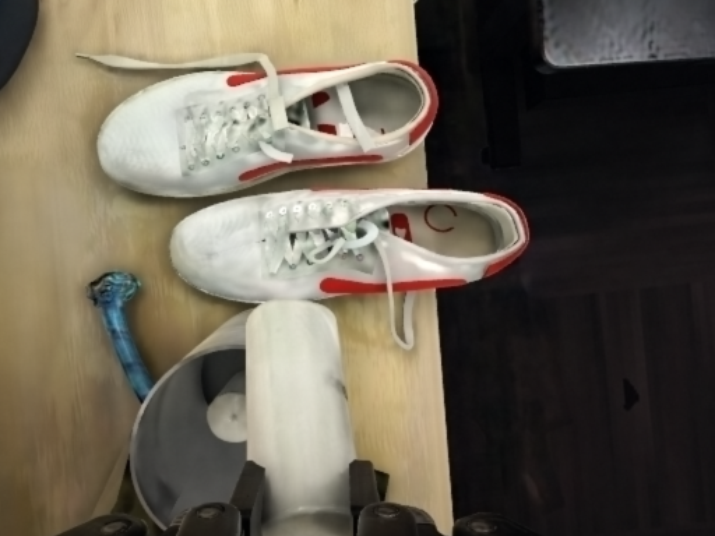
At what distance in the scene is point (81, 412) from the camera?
0.38 m

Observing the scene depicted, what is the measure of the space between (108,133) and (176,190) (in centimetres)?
6.0

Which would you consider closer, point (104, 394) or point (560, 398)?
point (104, 394)

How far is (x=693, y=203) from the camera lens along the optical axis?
131.4 centimetres

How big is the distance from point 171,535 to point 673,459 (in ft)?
5.05

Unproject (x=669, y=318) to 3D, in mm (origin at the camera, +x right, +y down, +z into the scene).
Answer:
(772, 125, 1324)

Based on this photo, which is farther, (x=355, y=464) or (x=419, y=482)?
(x=419, y=482)

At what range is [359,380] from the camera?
396 mm

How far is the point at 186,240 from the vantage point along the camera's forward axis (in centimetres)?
34.4

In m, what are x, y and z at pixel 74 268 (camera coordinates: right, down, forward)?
(-0.215, 0.001, 0.374)

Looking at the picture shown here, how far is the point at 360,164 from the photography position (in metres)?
0.39

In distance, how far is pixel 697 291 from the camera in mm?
1326

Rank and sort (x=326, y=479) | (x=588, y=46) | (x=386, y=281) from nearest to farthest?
(x=326, y=479)
(x=386, y=281)
(x=588, y=46)

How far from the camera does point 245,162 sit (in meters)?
0.33

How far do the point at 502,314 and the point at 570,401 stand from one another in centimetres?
27.6

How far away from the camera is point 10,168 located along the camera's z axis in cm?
36.6

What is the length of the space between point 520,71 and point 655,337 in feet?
2.42
